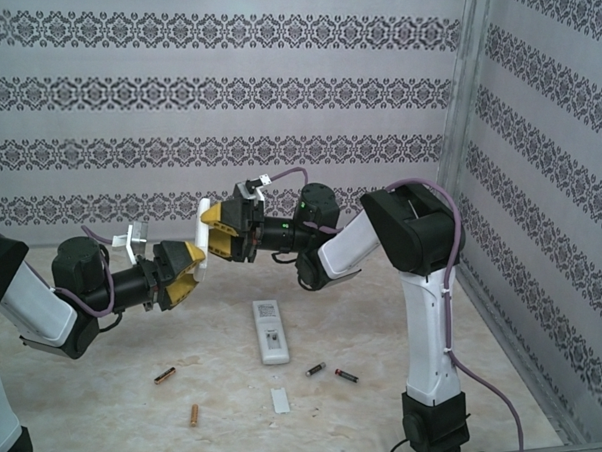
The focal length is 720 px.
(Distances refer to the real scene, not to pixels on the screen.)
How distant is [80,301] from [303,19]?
80.1 centimetres

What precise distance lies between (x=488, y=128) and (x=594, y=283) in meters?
0.492

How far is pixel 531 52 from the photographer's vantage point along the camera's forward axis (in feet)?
4.449

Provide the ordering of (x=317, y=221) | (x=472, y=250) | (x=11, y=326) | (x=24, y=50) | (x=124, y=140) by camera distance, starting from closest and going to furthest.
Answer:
(x=317, y=221) → (x=11, y=326) → (x=24, y=50) → (x=124, y=140) → (x=472, y=250)

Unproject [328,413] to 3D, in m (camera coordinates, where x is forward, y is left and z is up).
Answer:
(1.178, -0.045, -0.310)

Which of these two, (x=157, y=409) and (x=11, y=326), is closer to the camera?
(x=157, y=409)

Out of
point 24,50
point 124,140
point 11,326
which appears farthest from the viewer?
point 124,140

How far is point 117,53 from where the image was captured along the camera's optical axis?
1464 mm

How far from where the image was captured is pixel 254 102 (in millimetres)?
1563

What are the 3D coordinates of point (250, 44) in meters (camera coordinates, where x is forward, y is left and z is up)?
(1.501, 0.105, 0.379)

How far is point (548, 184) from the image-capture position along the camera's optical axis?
4.322 ft

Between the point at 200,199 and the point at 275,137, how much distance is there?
225 millimetres

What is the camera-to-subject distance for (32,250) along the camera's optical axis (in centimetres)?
157.9

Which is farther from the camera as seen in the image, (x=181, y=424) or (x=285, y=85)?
(x=285, y=85)

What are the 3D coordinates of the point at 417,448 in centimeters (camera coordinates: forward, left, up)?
(100.2, -16.4, -31.3)

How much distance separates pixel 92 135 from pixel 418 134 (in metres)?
0.730

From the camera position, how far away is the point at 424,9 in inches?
59.94

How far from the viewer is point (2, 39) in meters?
1.411

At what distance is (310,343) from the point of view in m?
1.337

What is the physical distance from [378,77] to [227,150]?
1.223ft

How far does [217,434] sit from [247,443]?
52 mm

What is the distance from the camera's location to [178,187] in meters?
1.626

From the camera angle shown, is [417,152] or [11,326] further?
[417,152]
